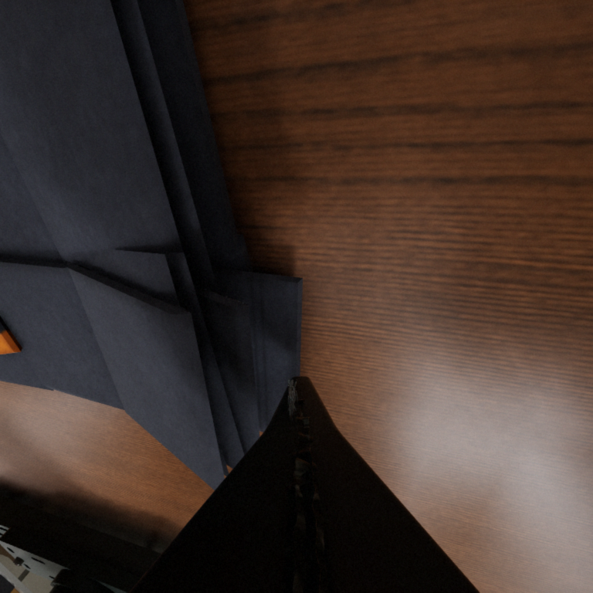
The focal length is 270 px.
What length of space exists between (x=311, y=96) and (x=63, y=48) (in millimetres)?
63

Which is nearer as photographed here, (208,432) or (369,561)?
(369,561)

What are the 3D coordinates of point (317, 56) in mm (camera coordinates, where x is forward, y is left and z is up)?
(74, -6, 66)

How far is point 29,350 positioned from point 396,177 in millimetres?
205

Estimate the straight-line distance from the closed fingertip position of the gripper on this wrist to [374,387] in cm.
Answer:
4.0

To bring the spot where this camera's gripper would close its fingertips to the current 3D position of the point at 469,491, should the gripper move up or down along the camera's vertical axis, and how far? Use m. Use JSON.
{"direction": "down", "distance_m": 0.063}

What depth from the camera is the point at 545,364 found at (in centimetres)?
9.6

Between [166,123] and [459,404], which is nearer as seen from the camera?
[166,123]

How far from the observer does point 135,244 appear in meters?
0.09

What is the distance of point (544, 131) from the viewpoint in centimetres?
7.0

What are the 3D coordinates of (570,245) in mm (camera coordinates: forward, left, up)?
(79, -81, 15)

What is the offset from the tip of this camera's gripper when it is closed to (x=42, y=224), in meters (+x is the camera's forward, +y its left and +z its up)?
(0.012, 0.106, 0.064)

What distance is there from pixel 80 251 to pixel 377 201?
11.2cm

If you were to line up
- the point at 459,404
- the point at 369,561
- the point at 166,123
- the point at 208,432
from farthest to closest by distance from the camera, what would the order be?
the point at 459,404
the point at 208,432
the point at 166,123
the point at 369,561

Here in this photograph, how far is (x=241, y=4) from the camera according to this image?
73 mm

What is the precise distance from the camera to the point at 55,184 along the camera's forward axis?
0.09 m

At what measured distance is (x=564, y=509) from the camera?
0.12 metres

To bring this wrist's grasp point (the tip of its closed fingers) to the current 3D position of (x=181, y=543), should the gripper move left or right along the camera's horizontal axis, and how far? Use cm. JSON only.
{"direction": "left", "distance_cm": 1.6}

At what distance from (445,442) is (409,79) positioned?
140 mm

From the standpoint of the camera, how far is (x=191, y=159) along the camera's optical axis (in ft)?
0.29

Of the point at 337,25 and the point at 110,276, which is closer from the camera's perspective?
the point at 337,25

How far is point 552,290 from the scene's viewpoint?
3.36 inches

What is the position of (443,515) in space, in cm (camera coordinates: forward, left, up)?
(14.5, -8.0, -11.9)

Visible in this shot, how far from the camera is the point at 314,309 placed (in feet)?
0.36

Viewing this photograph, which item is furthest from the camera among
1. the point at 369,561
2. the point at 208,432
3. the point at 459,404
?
the point at 459,404

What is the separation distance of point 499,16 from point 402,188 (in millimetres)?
41

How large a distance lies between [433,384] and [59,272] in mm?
163
